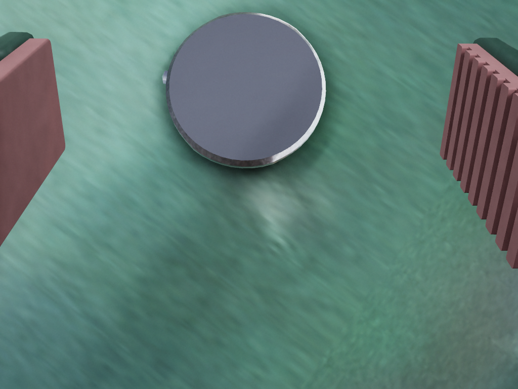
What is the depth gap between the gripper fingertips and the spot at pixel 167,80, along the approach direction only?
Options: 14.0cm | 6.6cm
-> 6.6cm
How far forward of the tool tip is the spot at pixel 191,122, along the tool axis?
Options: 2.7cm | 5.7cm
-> 5.7cm
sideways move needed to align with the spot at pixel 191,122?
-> 1.8cm left
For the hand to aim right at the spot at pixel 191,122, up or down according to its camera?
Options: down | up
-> down
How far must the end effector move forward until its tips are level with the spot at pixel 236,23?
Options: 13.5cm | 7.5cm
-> 7.5cm
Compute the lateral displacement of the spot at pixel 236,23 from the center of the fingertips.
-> 0.5cm left
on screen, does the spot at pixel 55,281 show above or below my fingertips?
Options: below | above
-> below
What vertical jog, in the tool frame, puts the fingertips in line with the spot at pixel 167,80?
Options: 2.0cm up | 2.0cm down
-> 2.0cm down
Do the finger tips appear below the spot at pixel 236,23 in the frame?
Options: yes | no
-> yes
